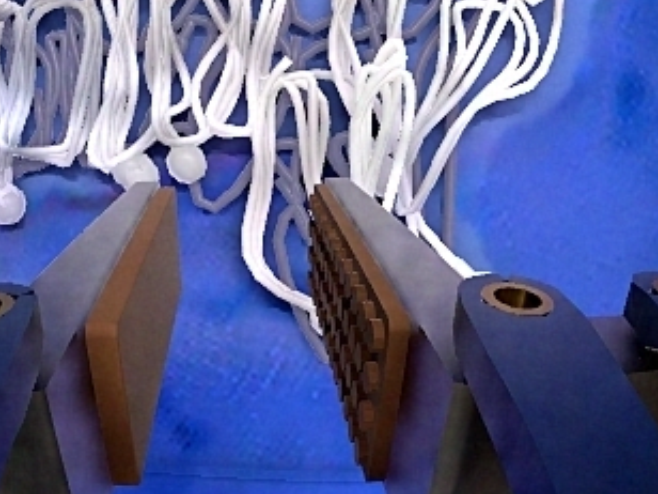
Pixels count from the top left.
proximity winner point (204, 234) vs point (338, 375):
point (338, 375)
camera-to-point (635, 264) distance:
0.23 meters
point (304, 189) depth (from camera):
0.22 meters
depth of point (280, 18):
0.21 meters
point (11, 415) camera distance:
0.03 meters
